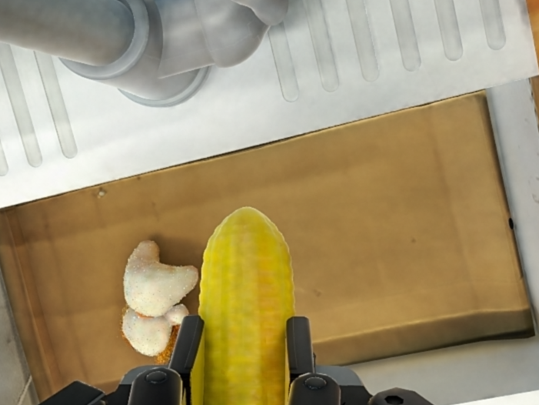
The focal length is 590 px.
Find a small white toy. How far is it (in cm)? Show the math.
Position in the image: (162, 323)
Opposite edges: (123, 294), (188, 312)
Span in pixels = √((188 − 123)² + (312 − 294)²) = 67 px
True span ≈ 4.0 cm
Distance from the camera = focal length × true span / span in pixels = 590 × 4.0 / 67 = 35.2 cm
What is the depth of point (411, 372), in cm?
34.2
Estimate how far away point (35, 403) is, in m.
0.392
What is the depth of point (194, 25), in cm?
20.7
